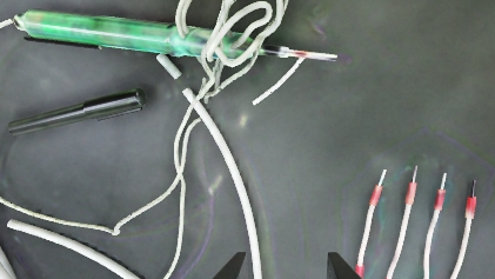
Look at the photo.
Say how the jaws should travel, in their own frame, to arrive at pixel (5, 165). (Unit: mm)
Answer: left 159 millimeters, down 11 millimeters, forward 93 millimeters
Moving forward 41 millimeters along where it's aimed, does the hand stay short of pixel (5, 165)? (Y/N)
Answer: Y
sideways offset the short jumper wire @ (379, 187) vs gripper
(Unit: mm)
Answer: right 45 millimeters
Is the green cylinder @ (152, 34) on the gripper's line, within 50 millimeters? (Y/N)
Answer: N
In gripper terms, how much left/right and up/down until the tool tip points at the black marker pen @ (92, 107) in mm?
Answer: left 96 millimeters, up 27 millimeters
